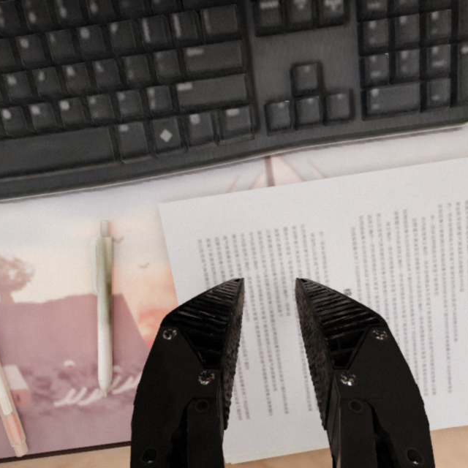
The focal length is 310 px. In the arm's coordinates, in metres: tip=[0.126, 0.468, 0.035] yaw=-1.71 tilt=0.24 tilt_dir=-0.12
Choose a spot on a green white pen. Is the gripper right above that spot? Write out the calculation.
Green white pen: at (105, 284)
Where the gripper would land: (267, 255)
Gap right in the image ≈ -0.121 m
Gap up in the image ≈ -0.022 m
Image right, in the arm's axes = (cos(yaw), sin(yaw)) = (cos(-1.71), sin(-1.71)) = (-0.139, -0.990)
Image up, in the arm's axes = (-sin(yaw), cos(yaw)) = (0.990, -0.139)
Move = gap right × image right + gap up × image up = -0.121 × (-0.139, -0.990) + (-0.022) × (0.990, -0.139) = (-0.005, 0.123) m
Goal = tip + move = (0.126, 0.468) + (-0.005, 0.123) = (0.121, 0.591) m
Length of the move = √((-0.005)² + 0.123²) = 0.123 m
Lined up (within 0.02 m)? 0.123 ≥ 0.02, so no
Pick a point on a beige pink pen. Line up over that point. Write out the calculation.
Beige pink pen: at (17, 439)
Where the gripper would land: (267, 255)
Gap right in the image ≈ -0.203 m
Gap up in the image ≈ -0.154 m
Image right, in the arm's axes = (cos(yaw), sin(yaw)) = (cos(-1.71), sin(-1.71)) = (-0.139, -0.990)
Image up, in the arm's axes = (-sin(yaw), cos(yaw)) = (0.990, -0.139)
Move = gap right × image right + gap up × image up = -0.203 × (-0.139, -0.990) + (-0.154) × (0.990, -0.139) = (-0.124, 0.222) m
Goal = tip + move = (0.126, 0.468) + (-0.124, 0.222) = (0.002, 0.690) m
Length of the move = √((-0.124)² + 0.222²) = 0.254 m
Lined up already (within 0.02 m)? 0.254 ≥ 0.02, so no
